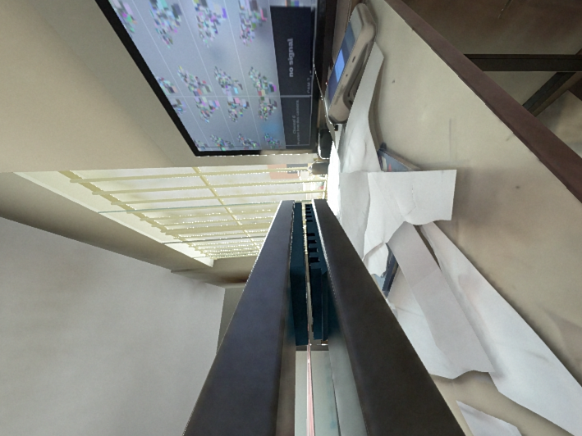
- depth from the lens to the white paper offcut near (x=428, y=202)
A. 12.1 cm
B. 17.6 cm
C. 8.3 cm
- B. 17.6 cm
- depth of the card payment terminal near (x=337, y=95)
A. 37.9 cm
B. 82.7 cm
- A. 37.9 cm
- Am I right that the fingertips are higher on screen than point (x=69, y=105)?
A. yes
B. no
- B. no
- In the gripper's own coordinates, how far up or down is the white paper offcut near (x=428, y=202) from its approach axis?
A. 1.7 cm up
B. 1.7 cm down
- B. 1.7 cm down
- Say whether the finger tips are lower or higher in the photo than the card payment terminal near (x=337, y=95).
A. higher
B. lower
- B. lower
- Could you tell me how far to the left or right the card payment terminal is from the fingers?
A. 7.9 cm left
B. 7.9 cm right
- B. 7.9 cm right
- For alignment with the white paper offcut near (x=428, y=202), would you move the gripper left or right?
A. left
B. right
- B. right
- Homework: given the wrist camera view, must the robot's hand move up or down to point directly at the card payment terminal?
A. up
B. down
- A. up
